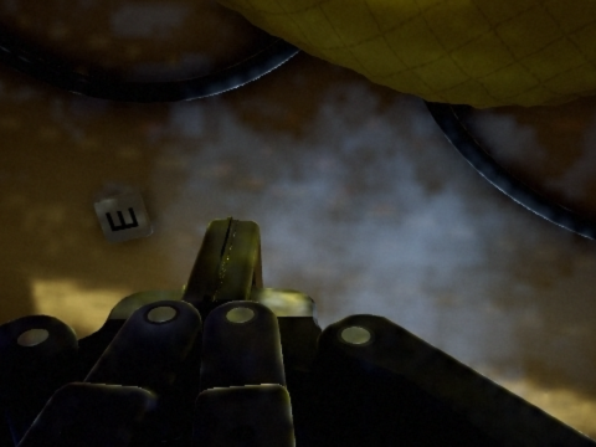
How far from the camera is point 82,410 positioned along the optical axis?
75 millimetres

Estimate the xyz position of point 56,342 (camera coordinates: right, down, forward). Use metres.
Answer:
(-0.036, 0.018, 0.094)

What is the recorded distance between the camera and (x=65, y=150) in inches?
9.63

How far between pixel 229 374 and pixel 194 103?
0.545 ft

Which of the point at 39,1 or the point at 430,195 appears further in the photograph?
the point at 430,195

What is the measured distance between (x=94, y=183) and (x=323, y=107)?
9.4 cm

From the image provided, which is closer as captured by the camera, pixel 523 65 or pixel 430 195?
pixel 523 65

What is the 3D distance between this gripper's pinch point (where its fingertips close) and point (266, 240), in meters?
0.11

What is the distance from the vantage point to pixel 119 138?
0.24 m

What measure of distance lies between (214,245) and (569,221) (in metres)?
0.17

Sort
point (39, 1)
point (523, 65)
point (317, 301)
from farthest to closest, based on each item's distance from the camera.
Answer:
point (317, 301)
point (39, 1)
point (523, 65)

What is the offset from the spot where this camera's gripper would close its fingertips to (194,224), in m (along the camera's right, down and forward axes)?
(-0.028, -0.008, 0.110)

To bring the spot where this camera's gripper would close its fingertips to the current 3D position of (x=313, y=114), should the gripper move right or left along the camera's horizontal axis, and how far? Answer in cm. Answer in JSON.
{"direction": "right", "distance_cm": 2.0}

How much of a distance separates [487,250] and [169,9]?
0.511 ft

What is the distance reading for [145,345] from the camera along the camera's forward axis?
0.09 meters

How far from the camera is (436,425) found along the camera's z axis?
0.08 meters

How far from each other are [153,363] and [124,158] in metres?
0.17

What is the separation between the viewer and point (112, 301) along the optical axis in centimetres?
27.1

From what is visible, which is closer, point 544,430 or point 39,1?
point 544,430

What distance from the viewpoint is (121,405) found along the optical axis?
0.248ft

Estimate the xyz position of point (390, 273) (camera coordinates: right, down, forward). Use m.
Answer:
(0.039, 0.021, 0.265)

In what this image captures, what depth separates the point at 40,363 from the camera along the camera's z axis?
0.09m

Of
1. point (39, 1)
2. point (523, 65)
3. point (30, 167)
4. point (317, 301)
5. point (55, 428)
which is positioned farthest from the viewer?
point (317, 301)

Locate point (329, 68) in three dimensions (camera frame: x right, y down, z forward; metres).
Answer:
(0.012, -0.057, 0.231)

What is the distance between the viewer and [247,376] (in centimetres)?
8.6

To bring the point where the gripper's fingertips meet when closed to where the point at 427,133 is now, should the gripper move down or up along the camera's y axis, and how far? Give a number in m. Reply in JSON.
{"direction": "up", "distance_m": 0.042}

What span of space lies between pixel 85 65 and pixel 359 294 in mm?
141
